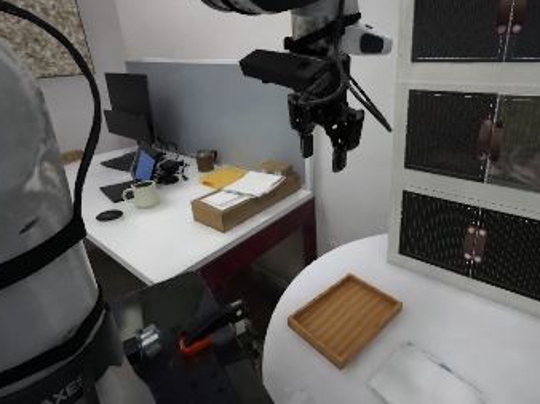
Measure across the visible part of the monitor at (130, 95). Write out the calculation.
Physical size ~ 37.0 cm
Endpoints: (130, 73), (130, 138)
Size in pixels = 138 - 73 = 65 px
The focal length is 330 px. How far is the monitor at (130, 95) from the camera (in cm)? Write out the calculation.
Distance = focal length * physical size / size in pixels = 330 * 37.0 / 65 = 187.8 cm
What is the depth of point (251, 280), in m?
2.103
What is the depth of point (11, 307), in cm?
21.4
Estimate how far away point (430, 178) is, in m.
0.845
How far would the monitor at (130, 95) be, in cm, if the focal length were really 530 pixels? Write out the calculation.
Distance = focal length * physical size / size in pixels = 530 * 37.0 / 65 = 301.7 cm
